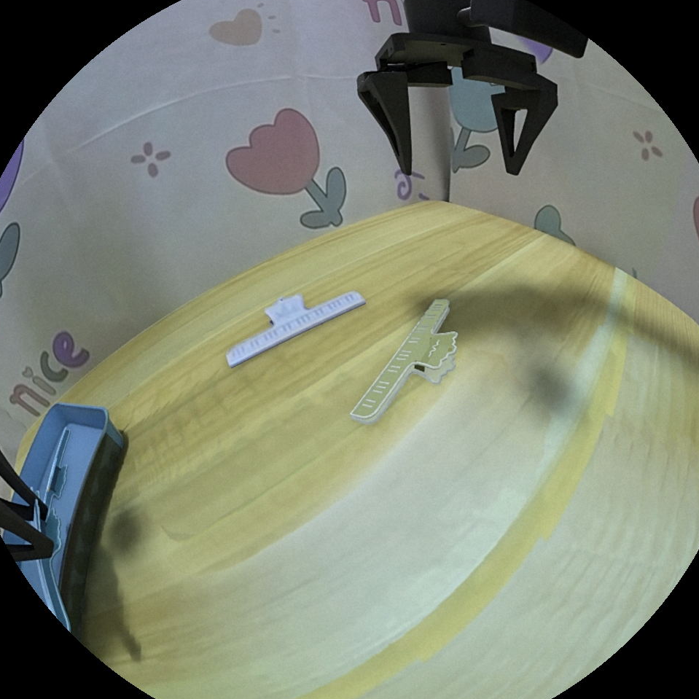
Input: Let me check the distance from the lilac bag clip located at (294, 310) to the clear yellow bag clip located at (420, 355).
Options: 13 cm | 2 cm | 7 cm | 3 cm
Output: 13 cm
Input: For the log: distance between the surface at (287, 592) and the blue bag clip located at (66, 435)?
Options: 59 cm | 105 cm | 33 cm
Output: 33 cm
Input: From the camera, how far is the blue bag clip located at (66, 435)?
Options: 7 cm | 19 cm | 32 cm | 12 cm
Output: 19 cm
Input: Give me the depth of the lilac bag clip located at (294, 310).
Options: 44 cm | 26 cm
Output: 26 cm
